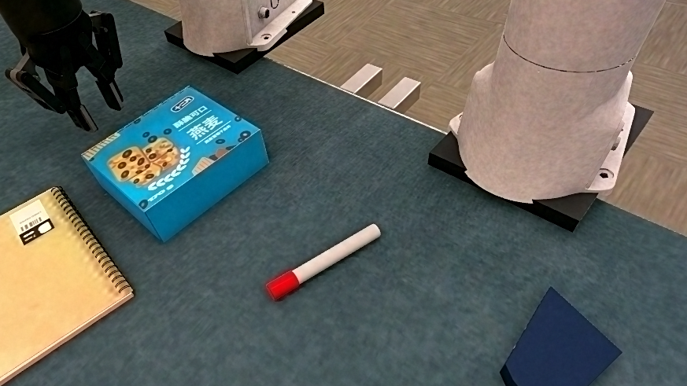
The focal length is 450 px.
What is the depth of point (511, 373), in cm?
36.4
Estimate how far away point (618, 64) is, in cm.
36.0
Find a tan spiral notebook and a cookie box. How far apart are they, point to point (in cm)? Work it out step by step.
Tan spiral notebook: at (68, 282), depth ≈ 47.4 cm
Cookie box: at (208, 150), depth ≈ 50.4 cm
Difference in the image plane ≈ 20.2 cm
Depth difference = 50.4 − 47.4 = 3.0 cm
Total distance = √(difference in the image plane² + depth difference²) = √(20.2² + 3.0²) = 20.4 cm
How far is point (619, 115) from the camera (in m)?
0.405
